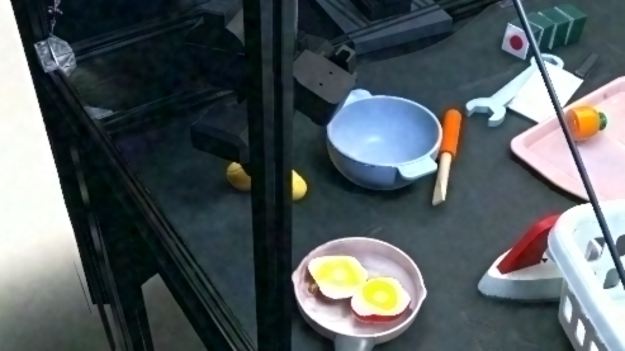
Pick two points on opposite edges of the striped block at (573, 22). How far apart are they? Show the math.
True size ≈ 5.1 cm
Edges: (568, 2), (579, 41)
Apparent size = √((579 - 568)² + (41 - 2)²) = 41 px
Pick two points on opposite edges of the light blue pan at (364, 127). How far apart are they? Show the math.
True size ≈ 11.7 cm
Edges: (326, 130), (437, 154)
Apparent size = √((437 - 326)² + (154 - 130)²) = 114 px
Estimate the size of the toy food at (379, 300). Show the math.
True size ≈ 5.4 cm
Edges: (350, 300), (410, 300)
Apparent size = 410 - 350 = 60 px
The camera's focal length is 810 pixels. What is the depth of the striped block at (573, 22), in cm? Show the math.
Distance from the camera = focal length · true size / apparent size = 810 · 5.1 / 41 = 100.8 cm
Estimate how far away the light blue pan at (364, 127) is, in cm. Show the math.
Distance from the camera = focal length · true size / apparent size = 810 · 11.7 / 114 = 83.1 cm
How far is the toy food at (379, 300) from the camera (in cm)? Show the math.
Distance from the camera = focal length · true size / apparent size = 810 · 5.4 / 60 = 72.9 cm
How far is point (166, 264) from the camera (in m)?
0.812
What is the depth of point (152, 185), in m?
0.892
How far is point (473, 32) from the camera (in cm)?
105.7
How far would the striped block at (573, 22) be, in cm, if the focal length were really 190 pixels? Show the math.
Distance from the camera = focal length · true size / apparent size = 190 · 5.1 / 41 = 23.6 cm
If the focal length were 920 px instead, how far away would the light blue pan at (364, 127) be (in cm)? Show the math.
Distance from the camera = focal length · true size / apparent size = 920 · 11.7 / 114 = 94.4 cm
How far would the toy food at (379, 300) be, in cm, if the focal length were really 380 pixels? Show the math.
Distance from the camera = focal length · true size / apparent size = 380 · 5.4 / 60 = 34.2 cm
